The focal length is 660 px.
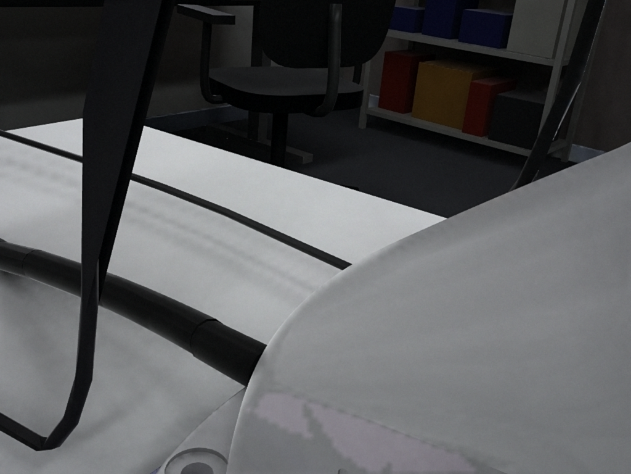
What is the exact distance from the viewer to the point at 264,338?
31.5 cm

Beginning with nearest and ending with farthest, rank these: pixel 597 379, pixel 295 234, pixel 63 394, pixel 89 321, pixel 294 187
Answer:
1. pixel 597 379
2. pixel 89 321
3. pixel 63 394
4. pixel 295 234
5. pixel 294 187

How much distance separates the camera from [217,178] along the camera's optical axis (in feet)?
1.717

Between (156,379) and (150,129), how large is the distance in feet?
1.338

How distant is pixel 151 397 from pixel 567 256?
0.204 metres

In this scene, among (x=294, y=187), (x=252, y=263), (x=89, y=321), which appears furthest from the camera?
(x=294, y=187)

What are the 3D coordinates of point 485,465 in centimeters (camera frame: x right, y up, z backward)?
(2.5, -3.4, -9.8)

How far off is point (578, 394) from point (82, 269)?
11.7 cm

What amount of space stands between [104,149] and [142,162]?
0.418 m

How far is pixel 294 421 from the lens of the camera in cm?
13.0

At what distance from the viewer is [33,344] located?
29.4 centimetres

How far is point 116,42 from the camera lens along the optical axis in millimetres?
128

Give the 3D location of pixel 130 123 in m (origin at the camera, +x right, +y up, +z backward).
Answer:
(-0.037, 0.023, -0.134)

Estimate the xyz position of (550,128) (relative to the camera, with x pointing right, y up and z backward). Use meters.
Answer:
(0.080, 0.037, -0.227)

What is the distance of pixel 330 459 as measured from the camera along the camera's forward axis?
0.124 m

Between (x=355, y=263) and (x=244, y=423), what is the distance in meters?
0.048

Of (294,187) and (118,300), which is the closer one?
(118,300)

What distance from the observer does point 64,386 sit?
269 millimetres

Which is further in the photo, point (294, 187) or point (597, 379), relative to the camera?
point (294, 187)

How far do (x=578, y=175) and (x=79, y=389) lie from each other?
0.455 ft

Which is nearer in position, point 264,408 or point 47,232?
point 264,408

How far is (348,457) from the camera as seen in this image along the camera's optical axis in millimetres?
120

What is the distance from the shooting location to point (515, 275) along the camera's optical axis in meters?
0.108
